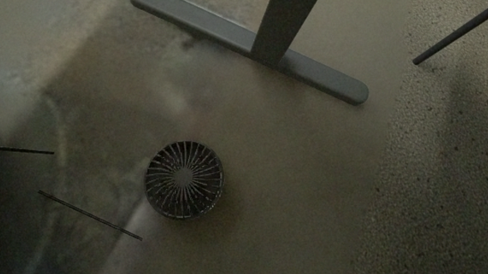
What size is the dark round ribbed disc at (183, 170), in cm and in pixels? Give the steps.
Physical size ≈ 15.7 cm
Opposite edges: (183, 139), (183, 220)
Size in the image = 220 - 139 = 81 px
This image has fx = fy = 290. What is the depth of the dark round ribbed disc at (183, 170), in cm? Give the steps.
Distance from the camera = focal length · physical size / size in the image = 290 · 15.7 / 81 = 56.2 cm
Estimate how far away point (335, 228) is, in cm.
65.7
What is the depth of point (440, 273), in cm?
66.6
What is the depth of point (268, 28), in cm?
61.9
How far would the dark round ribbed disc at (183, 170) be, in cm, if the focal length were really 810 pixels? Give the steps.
Distance from the camera = focal length · physical size / size in the image = 810 · 15.7 / 81 = 157.0 cm
